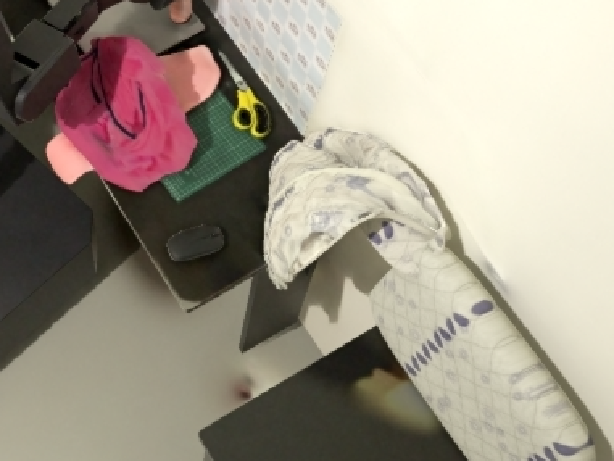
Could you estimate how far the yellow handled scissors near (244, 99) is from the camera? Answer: about 2.14m
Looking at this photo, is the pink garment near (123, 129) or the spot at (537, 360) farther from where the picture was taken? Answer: the pink garment near (123, 129)
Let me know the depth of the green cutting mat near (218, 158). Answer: about 2.09m
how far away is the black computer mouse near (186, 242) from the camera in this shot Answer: about 1.98m
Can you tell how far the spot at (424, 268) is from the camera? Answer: about 1.77m
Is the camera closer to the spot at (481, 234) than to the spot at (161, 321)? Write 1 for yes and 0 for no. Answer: 1
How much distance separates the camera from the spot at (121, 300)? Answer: about 2.72m
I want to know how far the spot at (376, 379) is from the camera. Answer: about 1.93m
